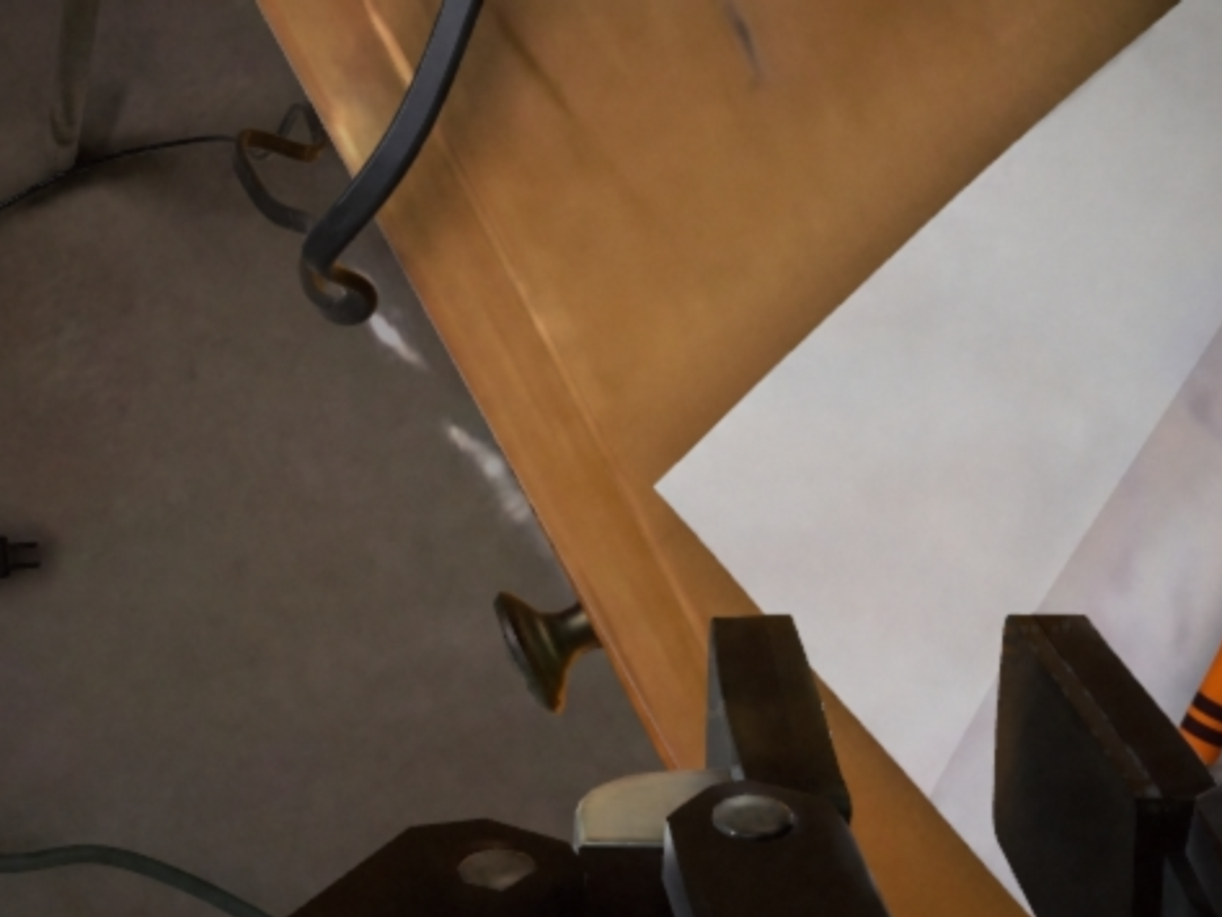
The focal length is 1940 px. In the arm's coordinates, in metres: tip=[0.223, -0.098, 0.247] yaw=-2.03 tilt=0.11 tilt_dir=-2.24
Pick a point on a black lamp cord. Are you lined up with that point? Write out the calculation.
Black lamp cord: at (430, 89)
Where the gripper would land: (610, 320)
Gap right in the image ≈ -0.029 m
Gap up in the image ≈ 0.038 m
Image right, in the arm's axes = (cos(yaw), sin(yaw)) = (cos(-2.03), sin(-2.03)) = (-0.443, -0.896)
Image up, in the arm's axes = (-sin(yaw), cos(yaw)) = (0.896, -0.443)
Move = gap right × image right + gap up × image up = -0.029 × (-0.443, -0.896) + 0.038 × (0.896, -0.443) = (0.047, 0.009) m
Target = tip + move = (0.223, -0.098) + (0.047, 0.009) = (0.270, -0.089) m
Length of the move = √(0.047² + 0.009²) = 0.048 m
Lined up (within 0.02 m)? 0.048 ≥ 0.02, so no
